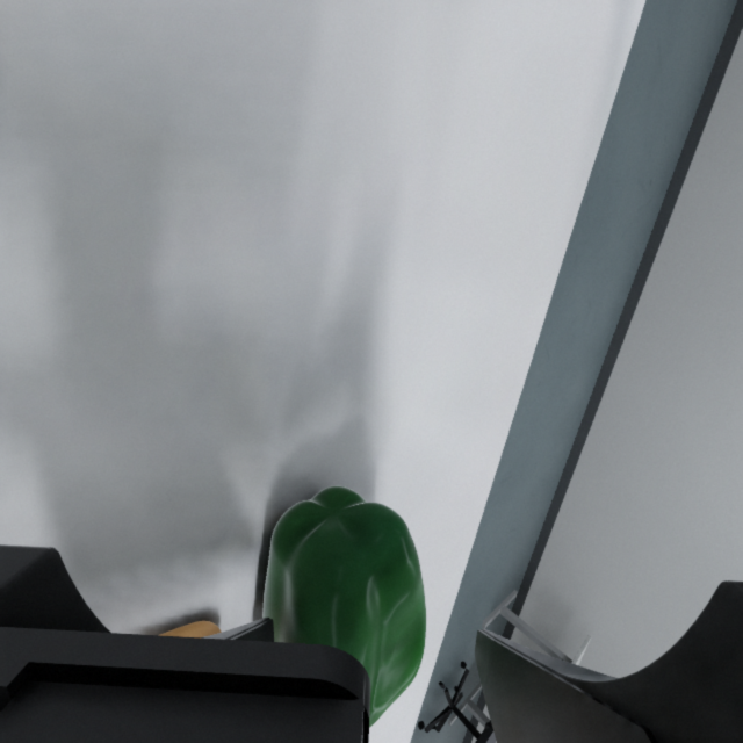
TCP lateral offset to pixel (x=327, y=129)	Left by 0.017 m
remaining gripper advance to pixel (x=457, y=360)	0.115 m
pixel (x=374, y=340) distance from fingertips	0.114 m
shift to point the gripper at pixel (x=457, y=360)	Right by 0.046 m / up by 0.073 m
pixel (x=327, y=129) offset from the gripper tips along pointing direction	0.035 m
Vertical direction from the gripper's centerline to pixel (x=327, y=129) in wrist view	Up
